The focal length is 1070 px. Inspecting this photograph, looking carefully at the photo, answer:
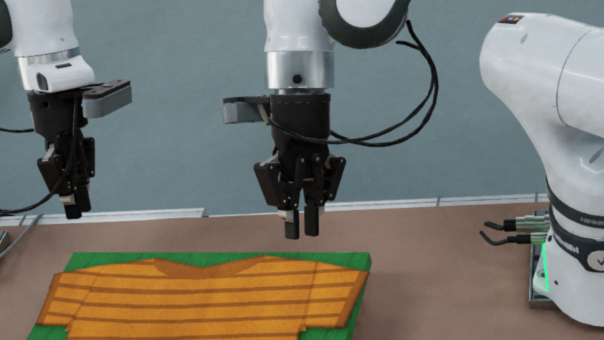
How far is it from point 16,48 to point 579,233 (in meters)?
0.78

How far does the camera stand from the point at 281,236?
63.48 inches

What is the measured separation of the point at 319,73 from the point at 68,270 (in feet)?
1.68

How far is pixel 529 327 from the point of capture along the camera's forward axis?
1.36 meters

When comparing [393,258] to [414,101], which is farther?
[414,101]

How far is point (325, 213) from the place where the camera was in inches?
64.07

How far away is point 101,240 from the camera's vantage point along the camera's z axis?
171.2 centimetres

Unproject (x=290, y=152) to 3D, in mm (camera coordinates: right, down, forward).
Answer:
(-14, -21, 1325)

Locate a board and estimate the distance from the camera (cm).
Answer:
(80, 262), 156.4 cm

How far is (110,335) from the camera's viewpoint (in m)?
1.43

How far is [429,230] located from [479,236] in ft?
0.25

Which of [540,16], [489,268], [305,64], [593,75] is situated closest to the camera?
[593,75]

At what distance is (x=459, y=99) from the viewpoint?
298.7cm

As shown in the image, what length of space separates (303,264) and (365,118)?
162.7 cm

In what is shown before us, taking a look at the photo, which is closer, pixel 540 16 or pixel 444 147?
pixel 540 16

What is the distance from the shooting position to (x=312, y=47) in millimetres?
1301

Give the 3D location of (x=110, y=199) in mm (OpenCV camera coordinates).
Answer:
(-547, 83, 3042)

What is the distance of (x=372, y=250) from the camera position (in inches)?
60.65
